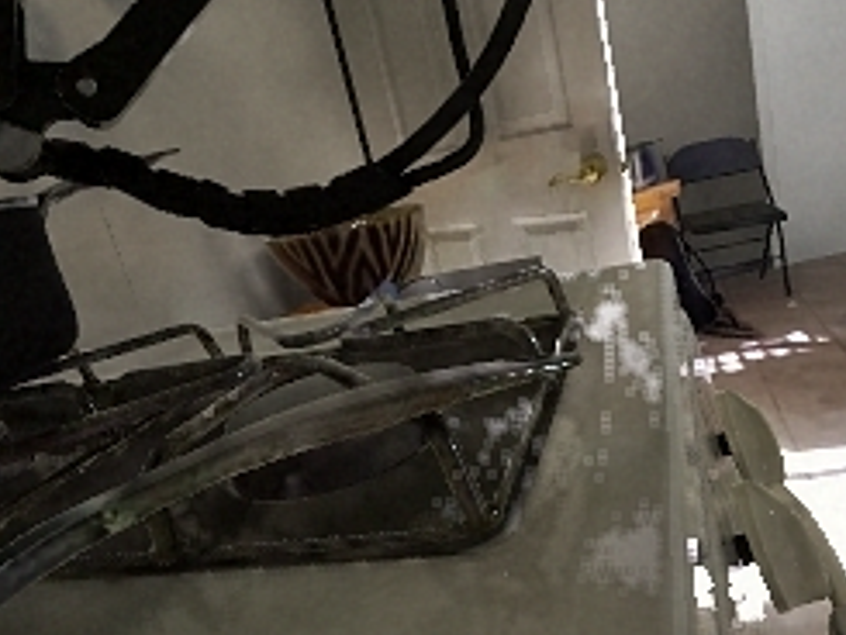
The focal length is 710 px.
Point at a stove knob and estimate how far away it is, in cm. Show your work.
Location: (789, 574)
Endpoints: (742, 481), (803, 603)
Span in pixels = √((803 − 742)² + (603 − 481)²) = 136 px
Physical span ≈ 5.2 cm
Depth = focal length × physical span / span in pixels = 710 × 5.2 / 136 = 27.1 cm
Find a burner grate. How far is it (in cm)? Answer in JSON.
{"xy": [257, 381], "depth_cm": 28.1}
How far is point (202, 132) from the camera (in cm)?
126.6
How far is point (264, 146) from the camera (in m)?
1.461
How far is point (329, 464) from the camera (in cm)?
28.5
